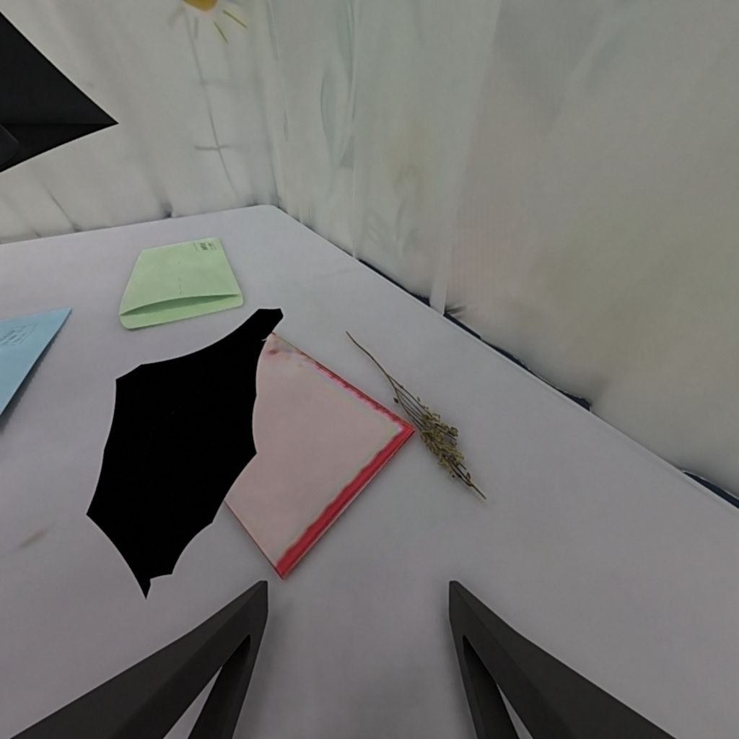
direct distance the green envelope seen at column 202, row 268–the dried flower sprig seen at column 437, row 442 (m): 0.348
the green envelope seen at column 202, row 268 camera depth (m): 0.339
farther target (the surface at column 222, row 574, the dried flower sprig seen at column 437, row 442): dried flower sprig seen at column 437, row 442
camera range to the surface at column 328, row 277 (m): 0.342
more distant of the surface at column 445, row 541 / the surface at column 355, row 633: surface at column 445, row 541
